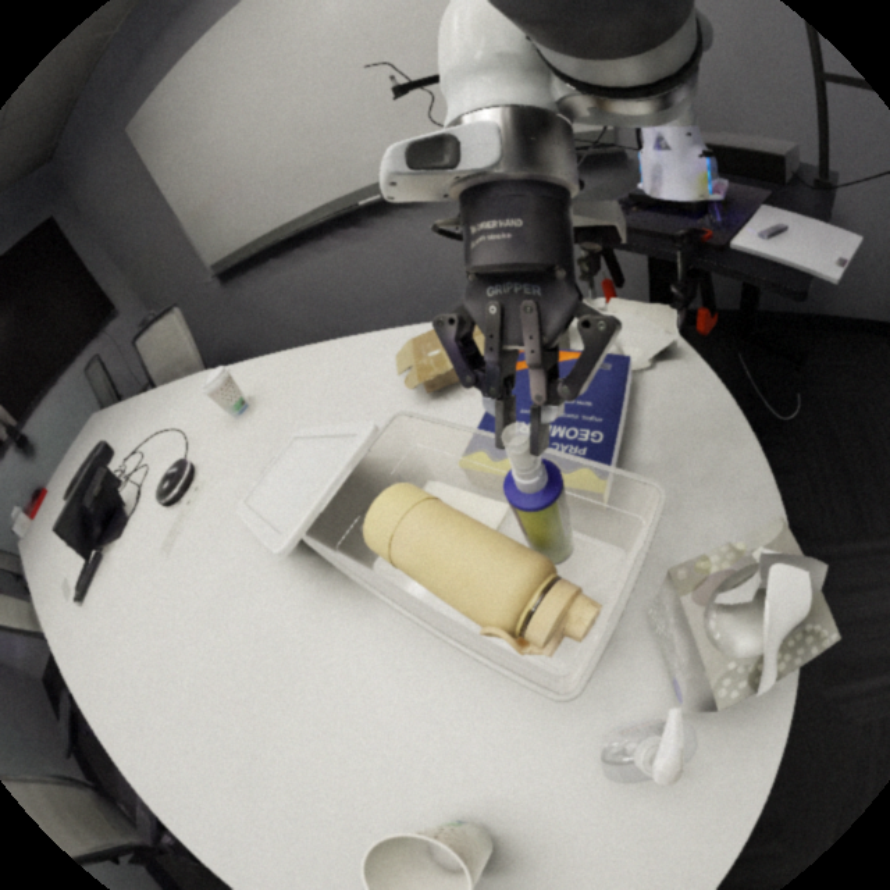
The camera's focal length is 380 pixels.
Which one is less deep in the scene, the clear plastic bottle cap at (518, 438) or the white box lid at (271, 505)?
The clear plastic bottle cap.
To grasp the yellow bottle at (426, 541), what opening width is needed?
About 9 cm.
Please compute the straight-line distance between the black touch panel at (82, 529) and the yellow bottle at (426, 541).
About 106 cm.
Work out how far the black touch panel is from the camera's viewpoint.
About 71 cm.
